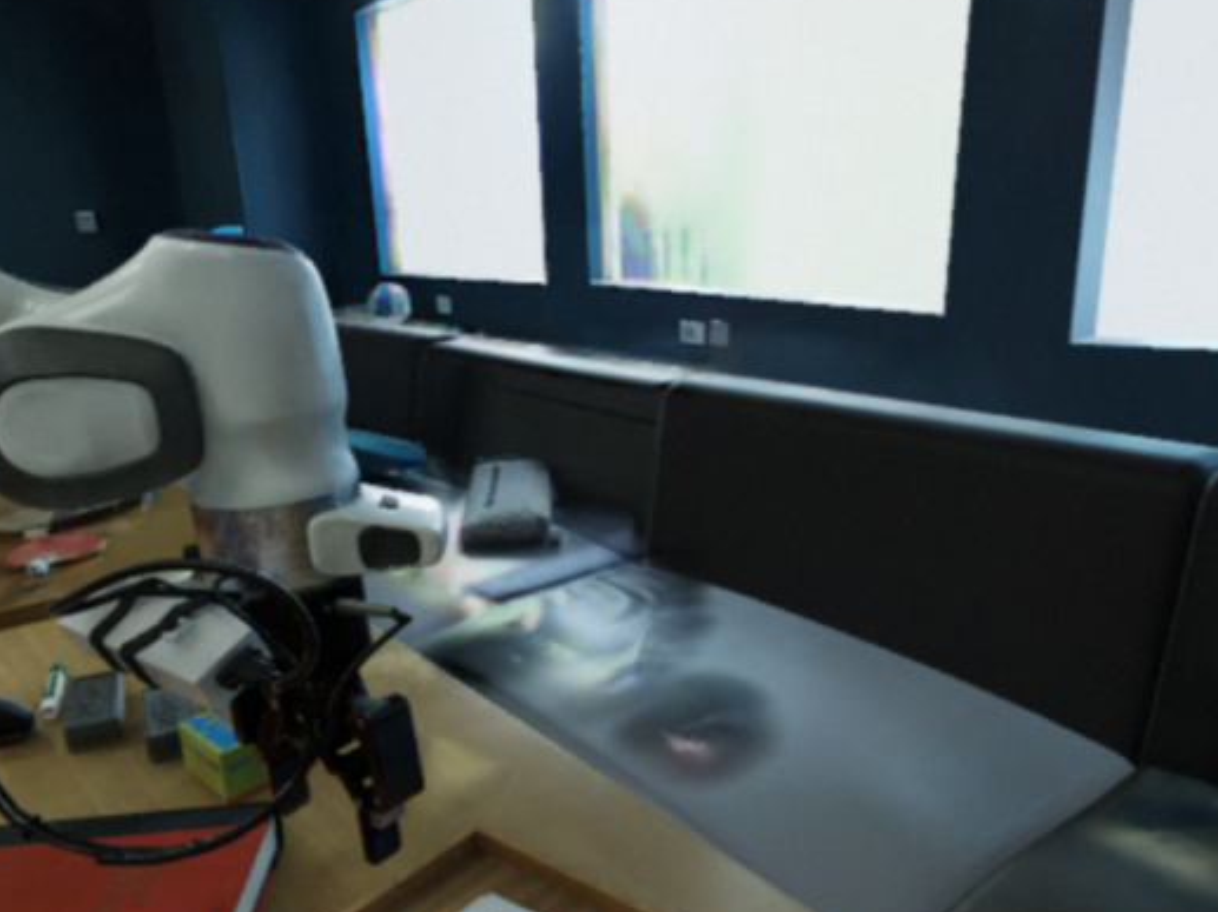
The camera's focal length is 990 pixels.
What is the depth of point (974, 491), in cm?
167.7
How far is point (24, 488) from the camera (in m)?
0.453
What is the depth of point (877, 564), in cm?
183.7
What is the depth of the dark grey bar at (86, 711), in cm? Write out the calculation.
Physical size: about 6.1 cm
Edge pixels: (66, 711), (124, 711)
Size in pixels = 124 - 66 = 58 px
Distance = focal length * physical size / size in pixels = 990 * 6.1 / 58 = 104.1 cm
